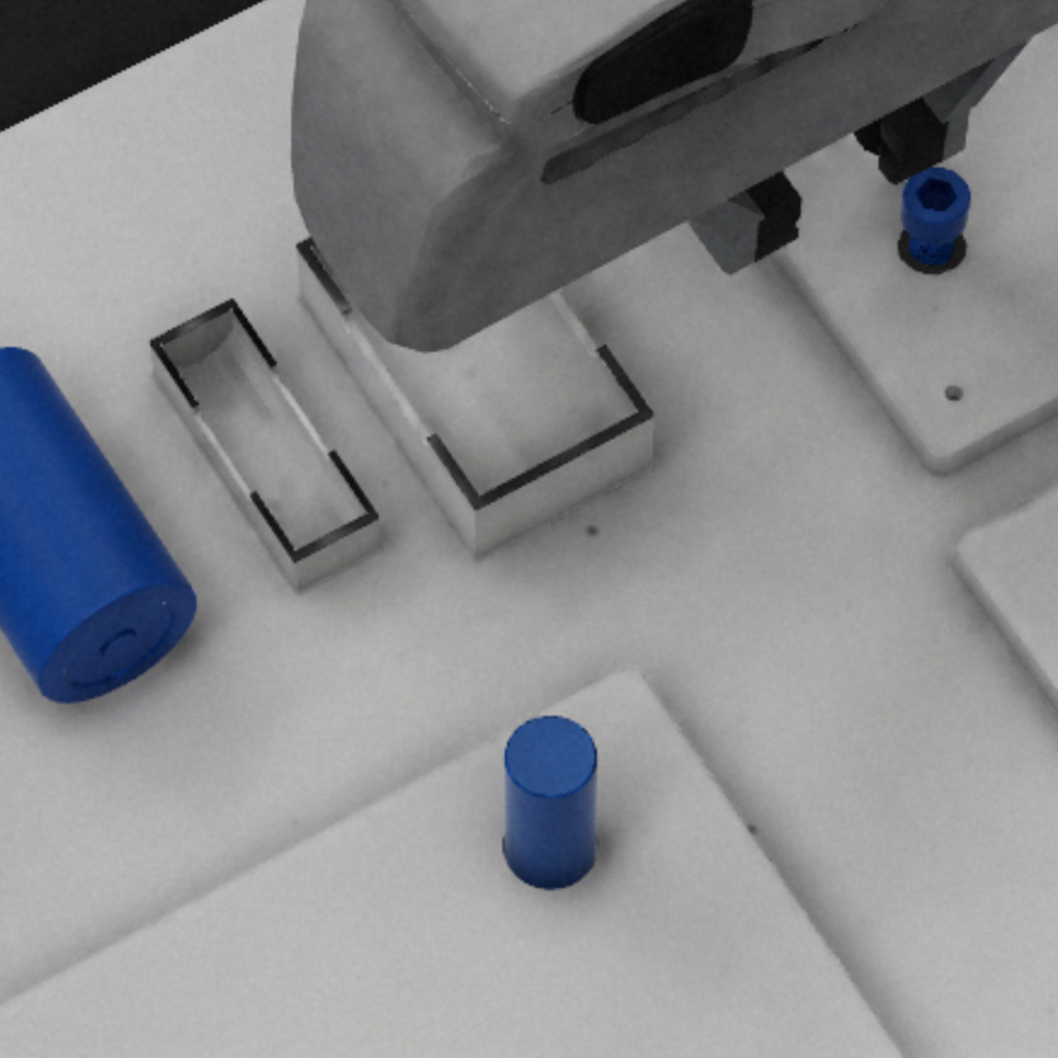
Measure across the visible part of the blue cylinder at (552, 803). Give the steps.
Physical size: about 1.6 cm
Endpoints: (504, 803), (596, 803)
Apparent size = 596 - 504 = 92 px
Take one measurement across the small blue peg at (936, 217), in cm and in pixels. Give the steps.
Physical size: about 1.3 cm
Endpoints: (900, 217), (968, 217)
Apparent size = 968 - 900 = 68 px
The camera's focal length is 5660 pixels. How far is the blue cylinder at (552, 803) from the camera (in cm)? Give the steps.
Depth = focal length * physical size / apparent size = 5660 * 1.6 / 92 = 98.4 cm
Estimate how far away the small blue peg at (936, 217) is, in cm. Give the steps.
Depth = focal length * physical size / apparent size = 5660 * 1.3 / 68 = 108.2 cm
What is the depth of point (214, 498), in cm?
105.7
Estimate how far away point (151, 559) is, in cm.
101.9
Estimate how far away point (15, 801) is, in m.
1.028
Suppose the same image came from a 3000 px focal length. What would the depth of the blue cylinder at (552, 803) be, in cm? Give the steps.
Depth = focal length * physical size / apparent size = 3000 * 1.6 / 92 = 52.2 cm
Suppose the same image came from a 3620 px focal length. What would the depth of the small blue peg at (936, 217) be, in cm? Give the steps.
Depth = focal length * physical size / apparent size = 3620 * 1.3 / 68 = 69.2 cm
